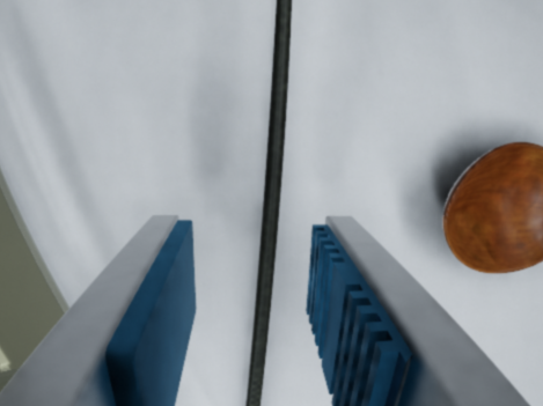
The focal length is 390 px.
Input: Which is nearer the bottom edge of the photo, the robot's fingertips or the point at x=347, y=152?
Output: The robot's fingertips
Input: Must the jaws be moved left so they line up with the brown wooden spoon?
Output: No
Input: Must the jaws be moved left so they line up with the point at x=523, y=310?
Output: No
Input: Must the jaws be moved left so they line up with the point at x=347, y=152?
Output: No
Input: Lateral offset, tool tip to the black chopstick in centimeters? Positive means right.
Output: +0.6
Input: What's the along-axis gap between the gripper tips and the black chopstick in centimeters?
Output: 2.8
